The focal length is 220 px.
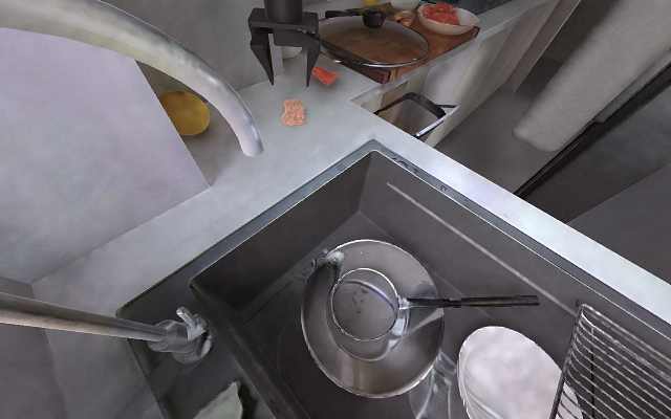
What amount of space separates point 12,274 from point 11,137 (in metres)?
0.159

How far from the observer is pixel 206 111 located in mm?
393

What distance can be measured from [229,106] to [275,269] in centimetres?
39.3

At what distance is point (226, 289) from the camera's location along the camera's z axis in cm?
34.4

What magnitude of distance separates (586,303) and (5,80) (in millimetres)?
642

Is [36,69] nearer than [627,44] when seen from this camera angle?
Yes

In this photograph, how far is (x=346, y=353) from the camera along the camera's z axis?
15.67 inches

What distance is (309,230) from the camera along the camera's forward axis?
1.443 ft

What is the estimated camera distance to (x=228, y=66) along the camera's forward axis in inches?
18.39

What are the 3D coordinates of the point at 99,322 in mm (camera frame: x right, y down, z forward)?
(-127, 61, 121)

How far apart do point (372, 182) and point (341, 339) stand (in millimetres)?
316

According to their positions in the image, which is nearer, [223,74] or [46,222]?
[46,222]

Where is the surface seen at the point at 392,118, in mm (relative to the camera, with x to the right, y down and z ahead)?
(198, -314, 778)

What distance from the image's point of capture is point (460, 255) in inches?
16.67

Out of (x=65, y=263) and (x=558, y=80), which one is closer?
(x=65, y=263)

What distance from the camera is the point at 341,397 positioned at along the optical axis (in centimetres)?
37.4

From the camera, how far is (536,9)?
121.5 centimetres
